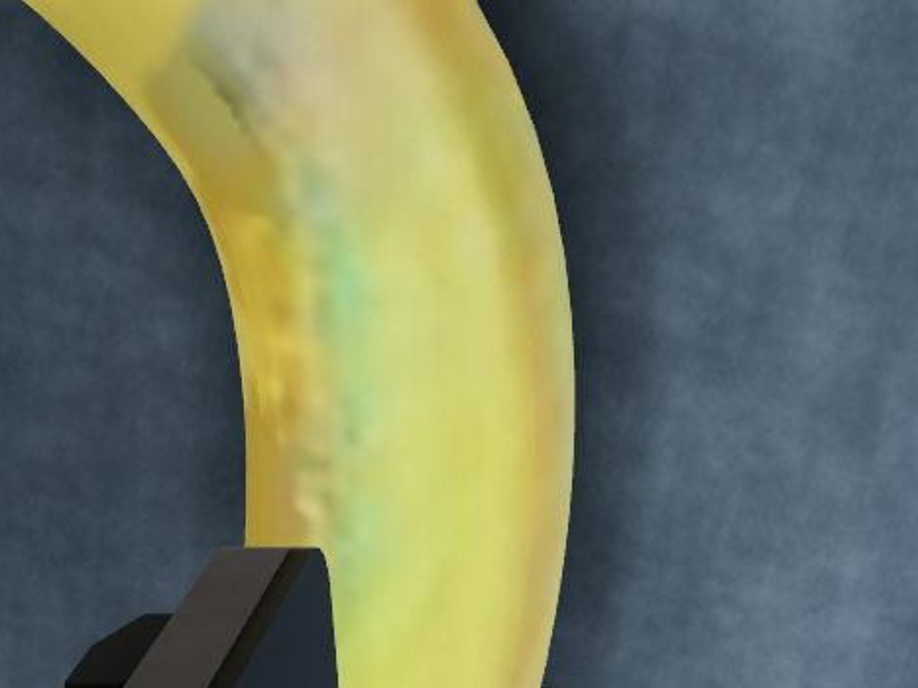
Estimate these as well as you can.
To line the gripper up with the spot at pixel (755, 360), it needs to move 0.1 inches left.
Seen from the wrist camera, the spot at pixel (435, 596) is offset from the fingertips by 1.6 inches left.
